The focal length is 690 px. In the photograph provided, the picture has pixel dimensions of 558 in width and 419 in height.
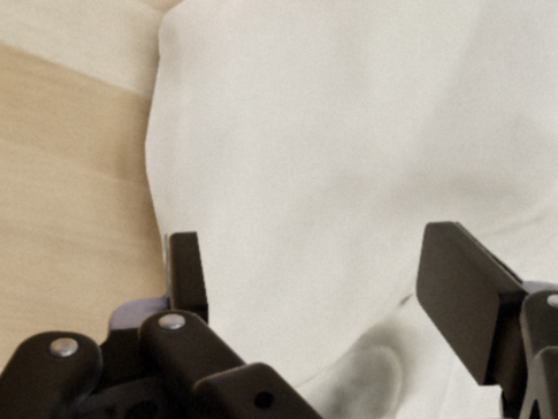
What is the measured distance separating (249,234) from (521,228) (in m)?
0.098

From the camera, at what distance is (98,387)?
0.108 metres

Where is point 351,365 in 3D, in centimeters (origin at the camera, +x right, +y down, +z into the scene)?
(3.0, 6.5, 28.9)

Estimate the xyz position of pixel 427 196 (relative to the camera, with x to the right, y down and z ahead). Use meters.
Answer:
(0.048, -0.004, 0.234)

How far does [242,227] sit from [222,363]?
0.126 meters

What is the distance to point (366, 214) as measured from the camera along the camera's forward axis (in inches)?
9.38

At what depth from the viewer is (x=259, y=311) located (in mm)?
248

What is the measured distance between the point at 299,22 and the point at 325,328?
108 mm

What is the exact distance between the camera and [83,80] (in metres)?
0.207

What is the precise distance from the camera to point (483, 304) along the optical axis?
0.465 feet

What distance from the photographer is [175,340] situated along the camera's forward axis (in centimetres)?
11.1

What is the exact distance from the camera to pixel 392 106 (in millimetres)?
227

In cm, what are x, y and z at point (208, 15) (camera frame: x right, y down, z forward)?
(-2.1, -5.6, 20.0)

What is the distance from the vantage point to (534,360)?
11.2 cm

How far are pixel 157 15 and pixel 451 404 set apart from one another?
19.2 centimetres

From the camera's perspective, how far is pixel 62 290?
229 millimetres
